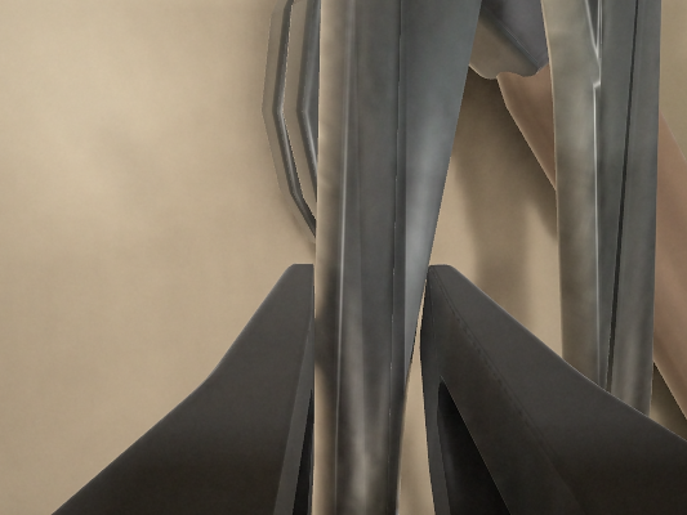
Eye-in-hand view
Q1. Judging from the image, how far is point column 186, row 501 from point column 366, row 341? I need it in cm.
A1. My estimate is 5.1 cm.

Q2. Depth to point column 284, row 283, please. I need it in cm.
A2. Looks like 7.9 cm.

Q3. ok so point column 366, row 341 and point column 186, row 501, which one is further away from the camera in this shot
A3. Point column 366, row 341 is deeper.

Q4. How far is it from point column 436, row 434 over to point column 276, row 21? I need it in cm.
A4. Roughly 8.3 cm in a straight line.

